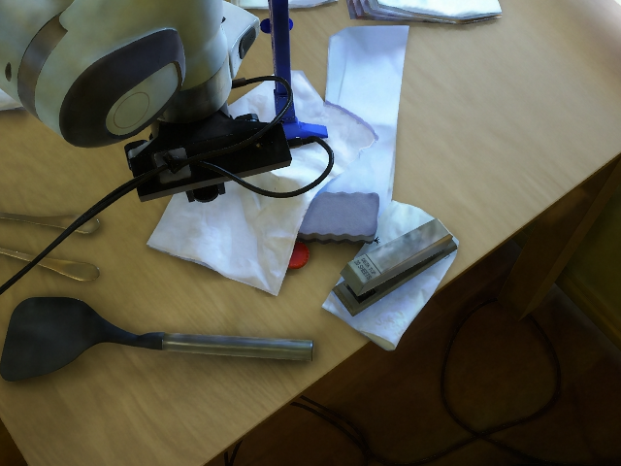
distance from the spatula at column 43, row 337 to the grey stapler at column 397, row 263 = 382 millimetres
the spatula at column 43, row 337 z-depth = 883 millimetres
closer to viewer the white strip at column 368, row 56 vs the grey stapler at column 397, row 263 = the grey stapler
the purple-grey sponge at column 335, row 216 distance from lens = 947 millimetres
camera-to-spot at pixel column 27, row 223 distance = 967 millimetres
